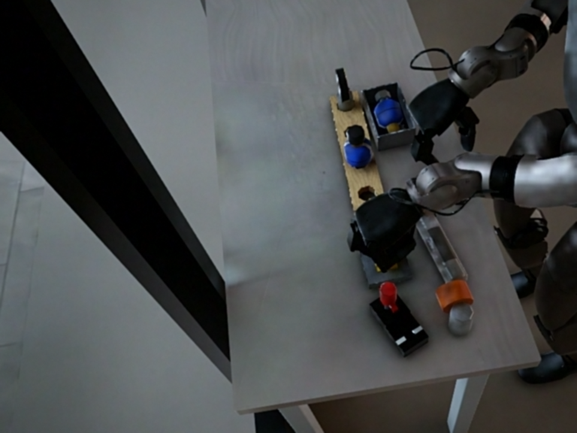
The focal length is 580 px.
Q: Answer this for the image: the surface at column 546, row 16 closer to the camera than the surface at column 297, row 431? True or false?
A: true
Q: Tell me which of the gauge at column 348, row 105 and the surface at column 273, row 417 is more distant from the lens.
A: surface at column 273, row 417
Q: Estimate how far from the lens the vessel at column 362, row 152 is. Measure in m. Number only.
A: 0.983
